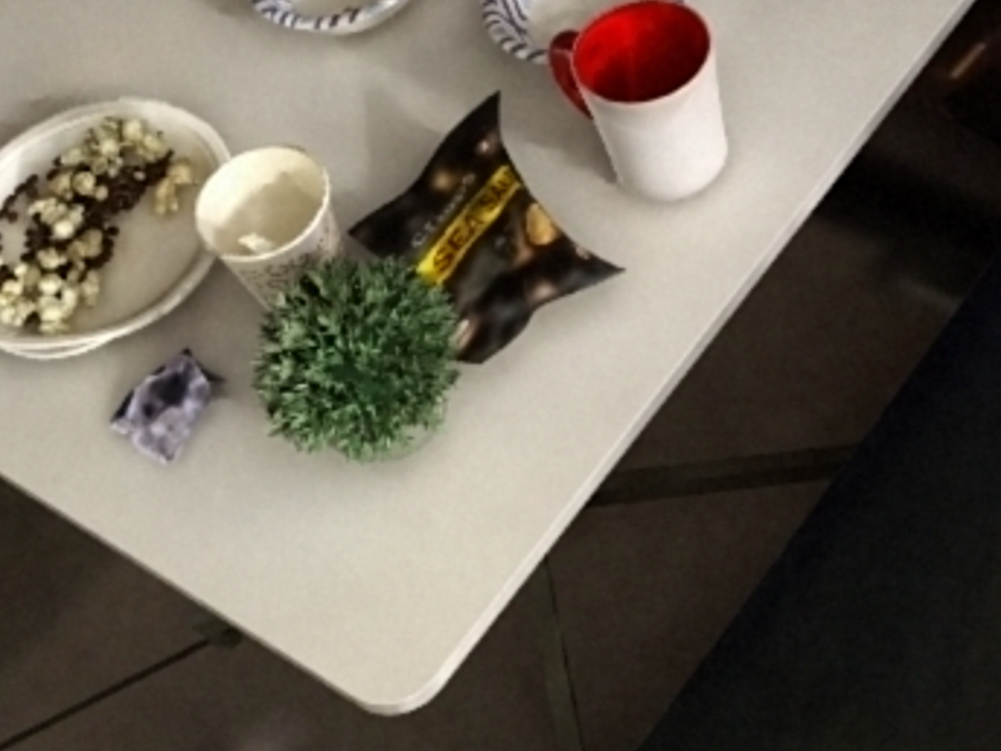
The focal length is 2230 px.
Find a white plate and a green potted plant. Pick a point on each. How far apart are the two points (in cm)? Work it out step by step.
White plate: pixel (170, 251), depth: about 155.8 cm
Green potted plant: pixel (347, 336), depth: about 132.4 cm
Gap across the image: about 15.5 cm
Depth gap = 155.8 - 132.4 = 23.4 cm
Distance = sqrt(gap across the image^2 + depth gap^2) = sqrt(15.5^2 + 23.4^2) = 28.1 cm
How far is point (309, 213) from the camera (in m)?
1.469
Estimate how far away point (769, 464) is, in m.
2.120
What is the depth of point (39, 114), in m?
1.666
